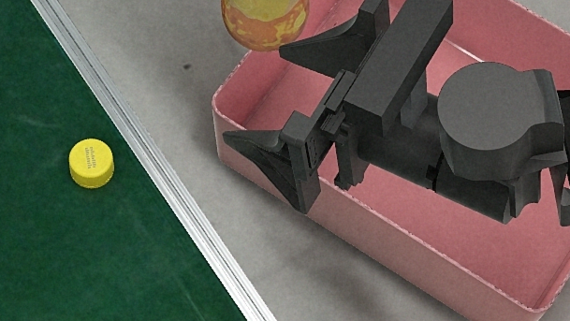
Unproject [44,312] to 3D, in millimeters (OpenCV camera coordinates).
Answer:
(-167, 106, 1088)

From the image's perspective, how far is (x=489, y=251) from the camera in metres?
1.344

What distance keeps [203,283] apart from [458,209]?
0.333 meters

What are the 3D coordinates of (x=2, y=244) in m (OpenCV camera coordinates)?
(-0.200, 0.060, 1.107)

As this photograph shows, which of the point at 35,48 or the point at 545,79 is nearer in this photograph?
the point at 545,79

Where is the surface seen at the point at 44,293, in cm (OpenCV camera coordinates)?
(-16.8, 9.3, 109.4)

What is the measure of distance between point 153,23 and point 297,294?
0.291 m

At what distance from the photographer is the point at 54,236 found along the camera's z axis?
43.80 inches

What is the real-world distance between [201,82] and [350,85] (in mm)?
455

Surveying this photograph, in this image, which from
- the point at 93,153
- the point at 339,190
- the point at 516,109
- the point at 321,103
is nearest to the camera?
the point at 516,109

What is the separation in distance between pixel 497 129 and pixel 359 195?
1.561ft

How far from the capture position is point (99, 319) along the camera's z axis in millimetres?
1088

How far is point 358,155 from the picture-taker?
39.29 inches

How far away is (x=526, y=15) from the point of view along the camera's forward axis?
133.9cm

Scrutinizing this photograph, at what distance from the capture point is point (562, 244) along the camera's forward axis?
135.1 cm

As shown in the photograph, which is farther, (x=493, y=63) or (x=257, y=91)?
(x=257, y=91)

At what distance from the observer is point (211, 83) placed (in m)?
1.401

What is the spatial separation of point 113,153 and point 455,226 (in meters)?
0.350

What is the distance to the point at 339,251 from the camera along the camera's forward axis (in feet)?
4.392

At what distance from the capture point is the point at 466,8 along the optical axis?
138.2 centimetres

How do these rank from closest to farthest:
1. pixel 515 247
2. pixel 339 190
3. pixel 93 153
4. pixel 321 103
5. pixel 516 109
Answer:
pixel 516 109 → pixel 321 103 → pixel 93 153 → pixel 339 190 → pixel 515 247

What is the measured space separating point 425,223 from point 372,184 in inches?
2.27

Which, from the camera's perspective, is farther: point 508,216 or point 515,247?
point 515,247
